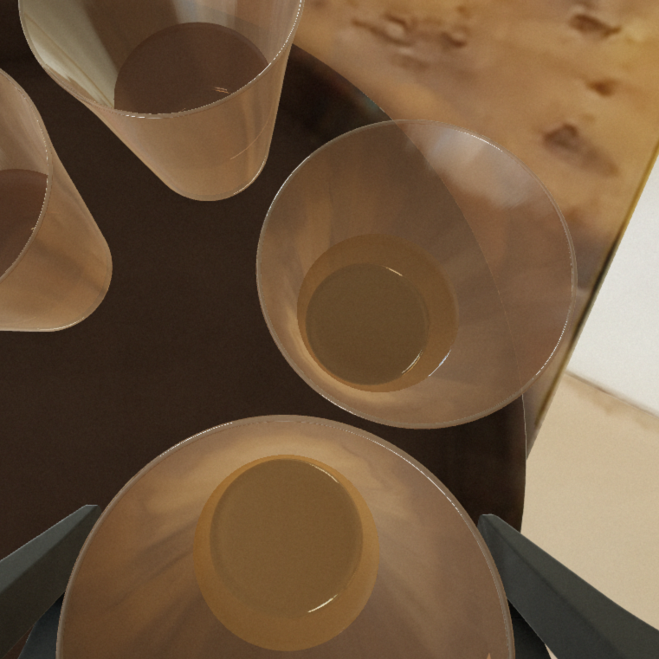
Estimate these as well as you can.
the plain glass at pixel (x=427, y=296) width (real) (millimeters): 78
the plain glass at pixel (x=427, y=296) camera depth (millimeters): 180
